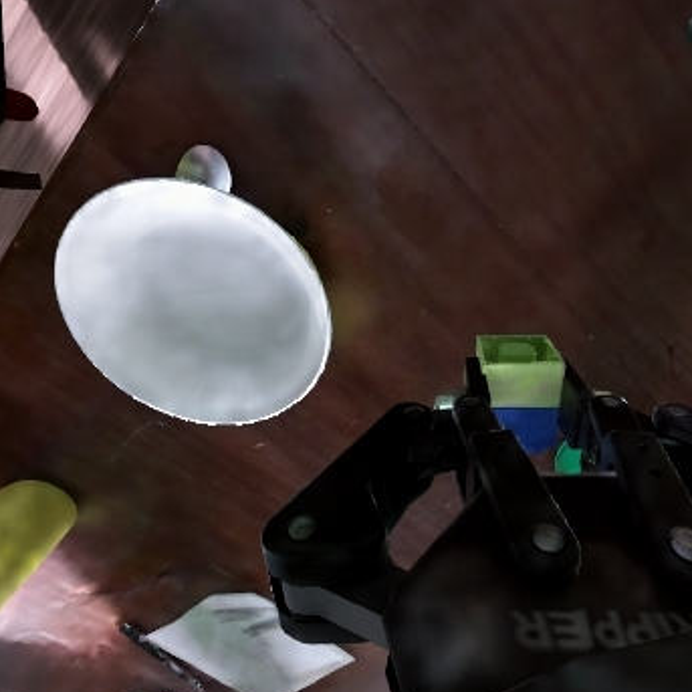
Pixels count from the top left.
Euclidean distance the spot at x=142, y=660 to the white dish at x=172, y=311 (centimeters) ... 44.7
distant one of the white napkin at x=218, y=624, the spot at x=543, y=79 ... white napkin at x=218, y=624
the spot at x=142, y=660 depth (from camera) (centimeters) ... 50.6
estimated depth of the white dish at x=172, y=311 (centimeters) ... 27.5
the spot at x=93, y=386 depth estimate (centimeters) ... 35.8
